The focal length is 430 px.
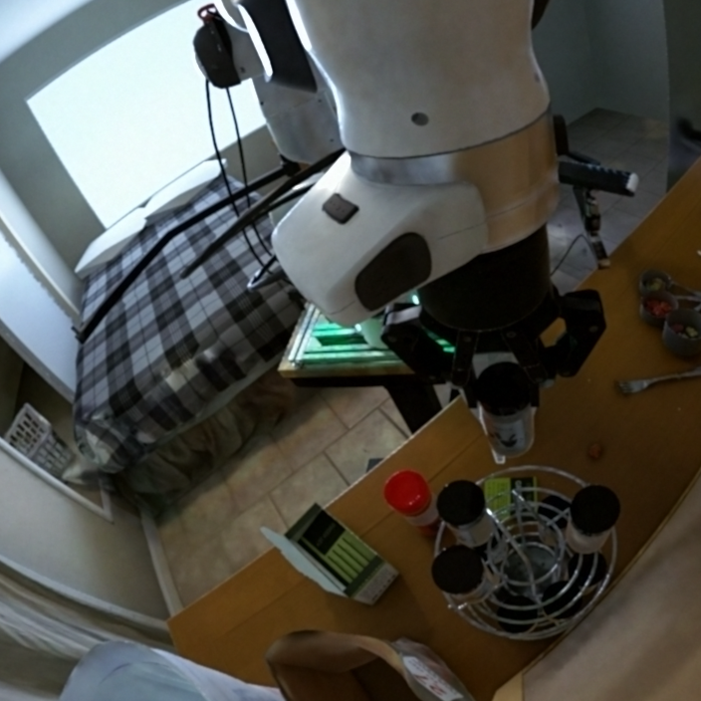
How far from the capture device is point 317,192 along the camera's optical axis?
0.175m

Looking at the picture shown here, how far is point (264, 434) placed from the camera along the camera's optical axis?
2023mm

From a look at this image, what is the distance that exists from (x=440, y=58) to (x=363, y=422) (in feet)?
5.881

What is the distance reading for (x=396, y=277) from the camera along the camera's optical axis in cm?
14.9

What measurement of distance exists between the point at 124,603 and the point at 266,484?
2.704ft

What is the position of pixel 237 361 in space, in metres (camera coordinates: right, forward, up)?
(-0.449, 1.658, -0.049)

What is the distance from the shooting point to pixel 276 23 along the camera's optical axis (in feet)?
0.436

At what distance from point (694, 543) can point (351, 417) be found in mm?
1727

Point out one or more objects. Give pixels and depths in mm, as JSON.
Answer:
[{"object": "wire spice rack", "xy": [537, 559], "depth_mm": 475}, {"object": "measuring cup", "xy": [669, 340], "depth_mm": 556}, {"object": "green tea box", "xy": [317, 535], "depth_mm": 576}]

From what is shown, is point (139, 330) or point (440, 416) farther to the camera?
point (139, 330)

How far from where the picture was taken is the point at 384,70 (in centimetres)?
11.0

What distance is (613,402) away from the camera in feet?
1.871

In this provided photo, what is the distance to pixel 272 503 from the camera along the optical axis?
1.752 meters

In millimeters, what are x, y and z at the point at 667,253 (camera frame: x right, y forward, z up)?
(656, 695, 195)

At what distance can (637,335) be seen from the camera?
24.44 inches

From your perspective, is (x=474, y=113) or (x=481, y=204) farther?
(x=481, y=204)

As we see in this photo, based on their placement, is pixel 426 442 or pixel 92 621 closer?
pixel 426 442

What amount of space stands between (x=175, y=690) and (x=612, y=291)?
0.910 meters
